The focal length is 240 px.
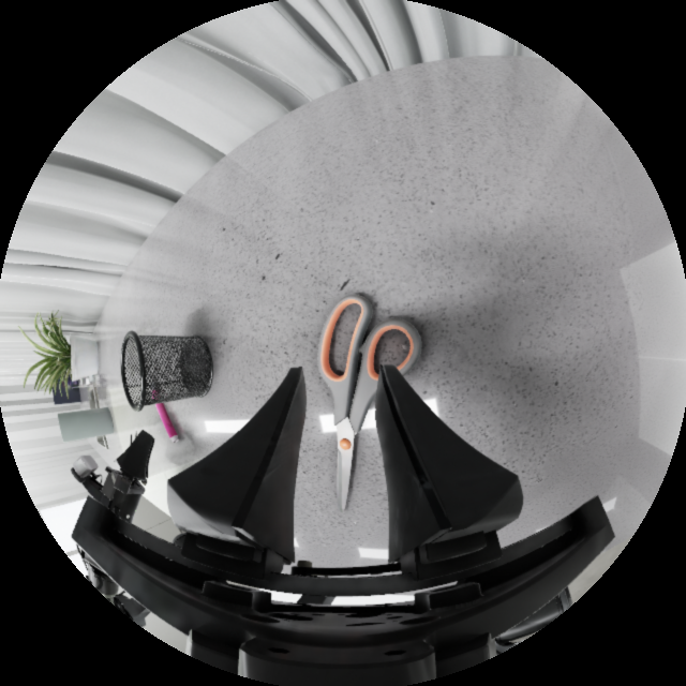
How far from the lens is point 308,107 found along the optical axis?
0.216m

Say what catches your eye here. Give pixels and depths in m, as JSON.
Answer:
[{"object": "black mesh bin", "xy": [199, 392], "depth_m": 0.256}, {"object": "spider plant", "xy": [74, 359], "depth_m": 0.489}]

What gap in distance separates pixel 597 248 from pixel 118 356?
2.959 ft

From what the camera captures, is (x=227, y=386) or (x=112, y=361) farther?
(x=112, y=361)

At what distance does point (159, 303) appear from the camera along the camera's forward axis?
1.082 ft

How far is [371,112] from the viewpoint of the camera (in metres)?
0.182

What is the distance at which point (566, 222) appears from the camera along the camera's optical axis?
0.118 metres

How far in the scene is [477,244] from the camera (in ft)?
0.499

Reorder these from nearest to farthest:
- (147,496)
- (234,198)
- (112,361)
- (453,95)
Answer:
(453,95) < (234,198) < (147,496) < (112,361)

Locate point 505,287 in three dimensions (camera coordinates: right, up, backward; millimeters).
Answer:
(119, 40, -145)

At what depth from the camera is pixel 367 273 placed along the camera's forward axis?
0.613 feet

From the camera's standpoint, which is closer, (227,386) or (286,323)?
(286,323)

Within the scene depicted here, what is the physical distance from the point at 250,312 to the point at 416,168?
0.703 ft

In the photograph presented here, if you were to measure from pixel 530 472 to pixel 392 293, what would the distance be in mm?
187

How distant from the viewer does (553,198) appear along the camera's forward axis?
120 millimetres

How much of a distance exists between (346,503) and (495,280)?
0.755 feet

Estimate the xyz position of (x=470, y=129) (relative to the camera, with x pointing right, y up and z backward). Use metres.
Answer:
(0.124, 0.208, -0.144)

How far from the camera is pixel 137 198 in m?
0.271
